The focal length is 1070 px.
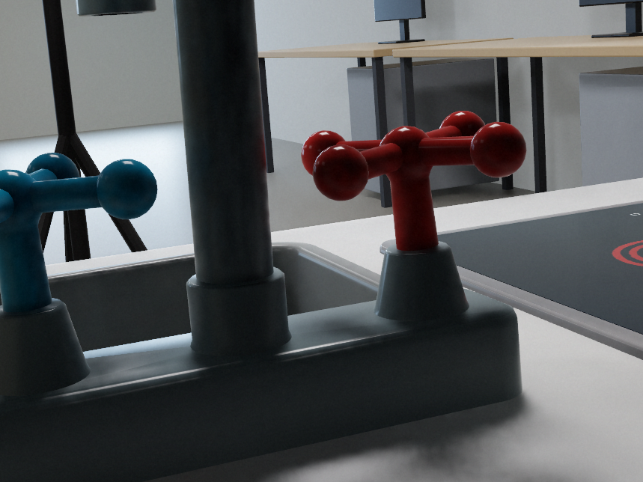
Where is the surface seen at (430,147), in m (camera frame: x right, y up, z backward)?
(0.024, 0.021, -0.235)

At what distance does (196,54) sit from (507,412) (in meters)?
0.10

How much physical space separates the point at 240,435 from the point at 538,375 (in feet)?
0.26

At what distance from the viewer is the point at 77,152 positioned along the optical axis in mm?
1416

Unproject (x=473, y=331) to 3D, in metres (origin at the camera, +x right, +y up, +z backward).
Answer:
(0.034, -0.020, -0.239)

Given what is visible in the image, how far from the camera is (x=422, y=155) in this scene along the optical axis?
23.7cm

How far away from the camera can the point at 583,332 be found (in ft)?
0.94

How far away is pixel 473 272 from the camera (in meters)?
0.35

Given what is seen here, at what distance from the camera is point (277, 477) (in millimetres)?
212

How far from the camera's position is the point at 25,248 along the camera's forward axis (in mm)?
211

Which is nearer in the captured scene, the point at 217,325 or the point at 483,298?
the point at 217,325

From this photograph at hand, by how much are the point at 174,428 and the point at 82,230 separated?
49.56 inches

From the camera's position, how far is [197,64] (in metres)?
0.22

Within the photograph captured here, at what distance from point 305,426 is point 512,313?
5.5 cm

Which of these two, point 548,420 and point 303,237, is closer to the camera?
point 548,420

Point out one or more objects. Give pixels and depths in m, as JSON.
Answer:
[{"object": "red faucet handle", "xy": [413, 212], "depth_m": 0.241}, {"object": "blue faucet handle", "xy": [134, 188], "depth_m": 0.204}, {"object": "faucet spout", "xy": [236, 224], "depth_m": 0.222}]

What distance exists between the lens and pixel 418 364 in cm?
23.5

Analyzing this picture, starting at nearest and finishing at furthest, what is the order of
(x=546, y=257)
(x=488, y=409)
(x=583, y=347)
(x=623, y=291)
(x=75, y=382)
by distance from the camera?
(x=75, y=382) → (x=488, y=409) → (x=583, y=347) → (x=623, y=291) → (x=546, y=257)
